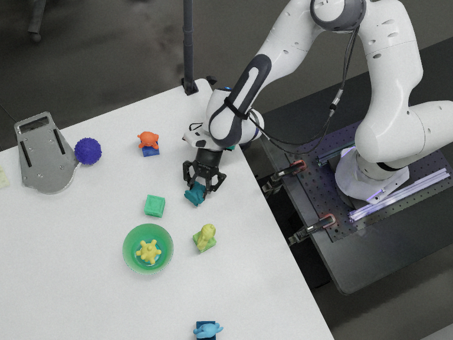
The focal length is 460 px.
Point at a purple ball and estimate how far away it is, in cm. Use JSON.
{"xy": [93, 154], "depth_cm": 145.7}
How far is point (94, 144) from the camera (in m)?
1.463
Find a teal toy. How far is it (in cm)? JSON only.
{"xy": [197, 193], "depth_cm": 142.1}
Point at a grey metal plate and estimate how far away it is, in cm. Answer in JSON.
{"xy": [44, 151], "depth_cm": 150.6}
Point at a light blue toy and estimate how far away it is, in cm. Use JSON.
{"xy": [209, 327], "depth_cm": 123.7}
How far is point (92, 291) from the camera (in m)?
1.391
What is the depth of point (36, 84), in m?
2.427
